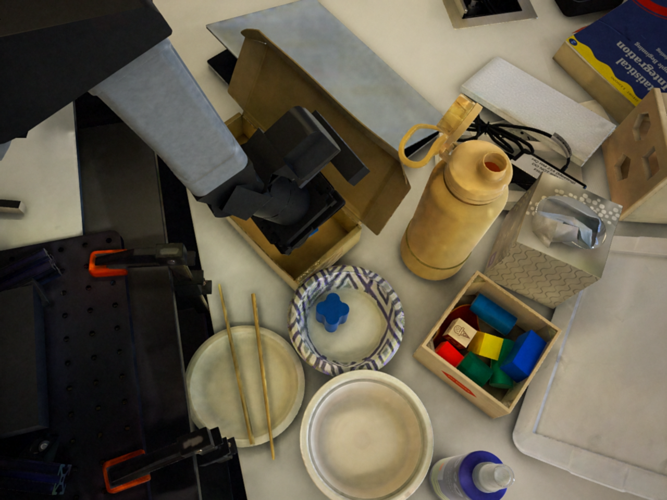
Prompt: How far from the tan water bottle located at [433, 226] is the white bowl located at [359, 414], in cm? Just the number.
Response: 25.5

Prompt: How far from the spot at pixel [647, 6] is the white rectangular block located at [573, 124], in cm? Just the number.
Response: 29.8

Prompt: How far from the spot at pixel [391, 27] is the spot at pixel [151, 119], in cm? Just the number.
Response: 70.5

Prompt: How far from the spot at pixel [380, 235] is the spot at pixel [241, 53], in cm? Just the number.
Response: 32.5

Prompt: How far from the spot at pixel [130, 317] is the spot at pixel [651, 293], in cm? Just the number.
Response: 64.0

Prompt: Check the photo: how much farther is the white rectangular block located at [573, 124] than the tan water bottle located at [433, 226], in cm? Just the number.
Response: 20.8

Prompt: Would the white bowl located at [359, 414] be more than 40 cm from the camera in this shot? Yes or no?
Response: yes

